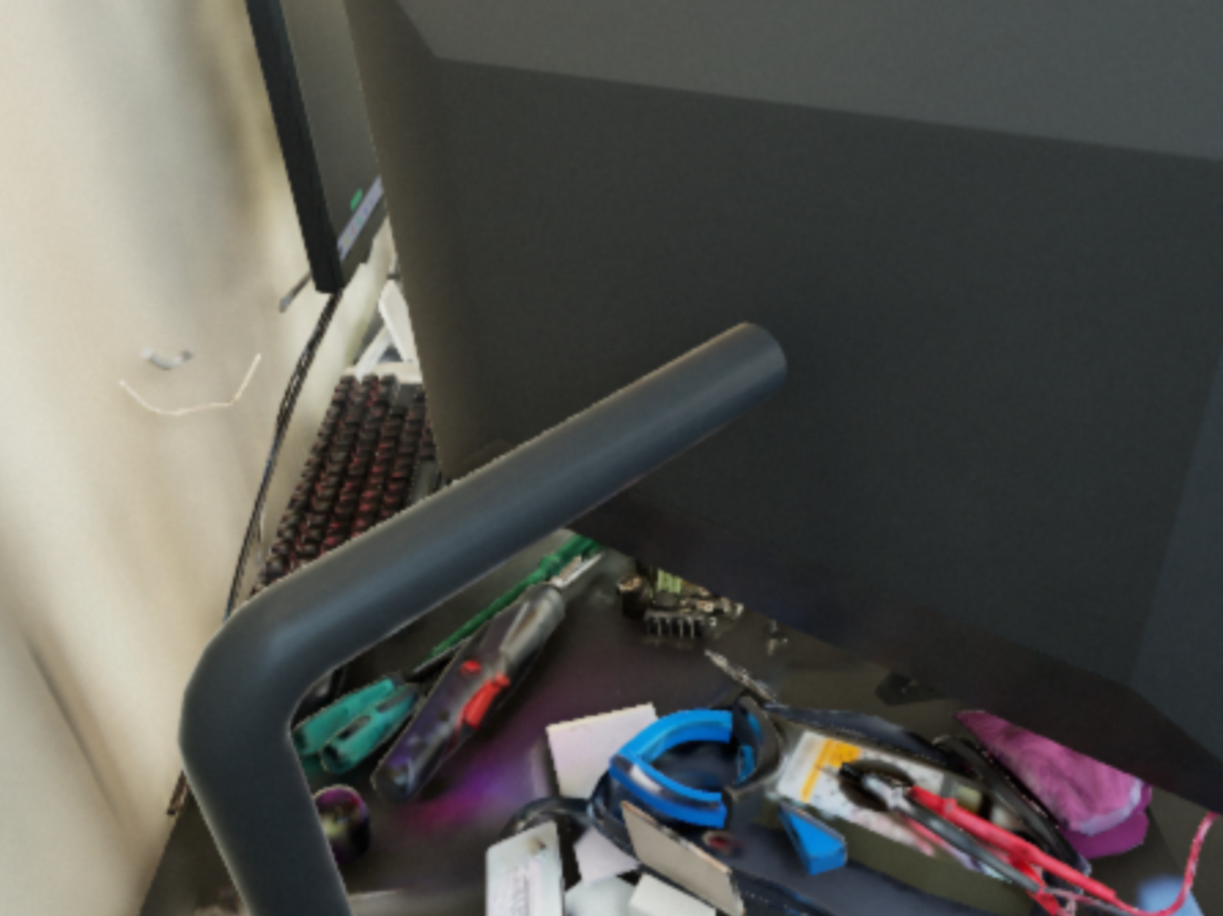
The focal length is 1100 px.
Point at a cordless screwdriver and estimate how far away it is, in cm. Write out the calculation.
Pixel: (409, 763)
Endpoints: (455, 657), (508, 698)
Size in the image = √((508 − 455)² + (698 − 657)²) = 67 px
Actual size ≈ 4.5 cm
Distance = focal length × actual size ÷ size in the image = 1100 × 4.5 ÷ 67 = 73.9 cm
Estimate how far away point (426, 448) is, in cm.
98.2
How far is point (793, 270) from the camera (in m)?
0.409
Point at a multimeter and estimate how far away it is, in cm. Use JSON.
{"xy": [941, 840], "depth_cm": 58.2}
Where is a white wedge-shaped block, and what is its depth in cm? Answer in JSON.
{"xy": [533, 873], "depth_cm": 60.6}
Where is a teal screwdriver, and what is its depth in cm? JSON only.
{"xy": [305, 741], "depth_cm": 72.8}
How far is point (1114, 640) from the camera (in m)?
0.401
